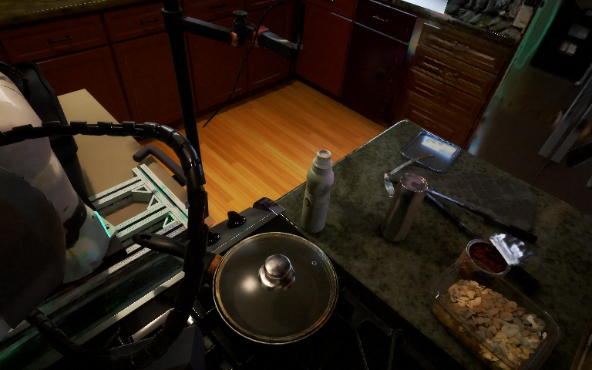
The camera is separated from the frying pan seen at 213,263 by 23.3 inches.
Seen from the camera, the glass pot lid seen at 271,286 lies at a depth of 21.1 inches.
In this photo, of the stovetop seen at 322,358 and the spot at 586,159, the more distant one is the spot at 586,159.
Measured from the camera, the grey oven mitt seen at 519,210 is 33.3 inches away.
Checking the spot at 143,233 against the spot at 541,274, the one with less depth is the spot at 143,233.
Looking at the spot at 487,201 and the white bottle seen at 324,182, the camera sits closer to the white bottle seen at 324,182.
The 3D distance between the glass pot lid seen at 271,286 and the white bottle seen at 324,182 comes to 8.7 inches.
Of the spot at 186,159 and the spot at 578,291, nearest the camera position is the spot at 186,159.
